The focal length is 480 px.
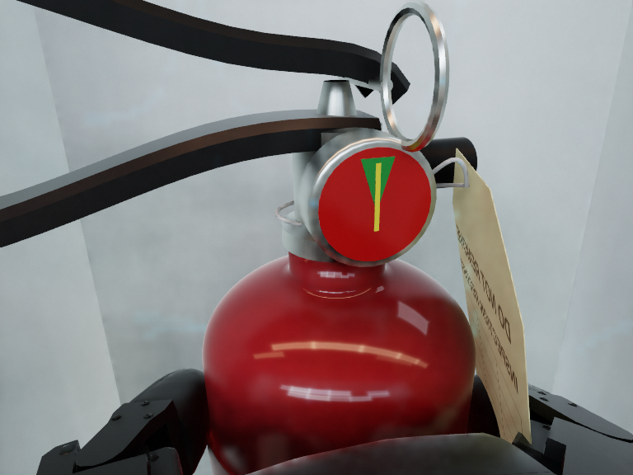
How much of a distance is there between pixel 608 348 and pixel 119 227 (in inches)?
8.66

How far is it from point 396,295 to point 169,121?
5.59 inches

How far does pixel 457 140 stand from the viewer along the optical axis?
122 millimetres

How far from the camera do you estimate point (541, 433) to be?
10.0 centimetres

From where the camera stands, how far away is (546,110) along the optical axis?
0.626 feet

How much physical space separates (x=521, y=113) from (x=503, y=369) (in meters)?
0.125

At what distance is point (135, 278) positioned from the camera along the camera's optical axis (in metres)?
0.247

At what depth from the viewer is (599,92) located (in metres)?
0.186

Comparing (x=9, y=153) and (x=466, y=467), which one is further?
(x=9, y=153)

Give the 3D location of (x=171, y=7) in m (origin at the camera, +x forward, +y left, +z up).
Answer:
(0.194, 0.059, 0.093)

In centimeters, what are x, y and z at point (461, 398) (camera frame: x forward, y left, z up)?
(11.5, -3.5, -3.9)

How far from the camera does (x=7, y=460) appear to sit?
196mm

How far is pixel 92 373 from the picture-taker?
25.3 cm

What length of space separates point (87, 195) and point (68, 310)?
6.24 inches

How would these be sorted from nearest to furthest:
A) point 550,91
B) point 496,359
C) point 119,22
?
point 119,22, point 496,359, point 550,91

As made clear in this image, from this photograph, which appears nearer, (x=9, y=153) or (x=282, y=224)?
(x=282, y=224)

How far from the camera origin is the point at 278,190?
21.8 centimetres
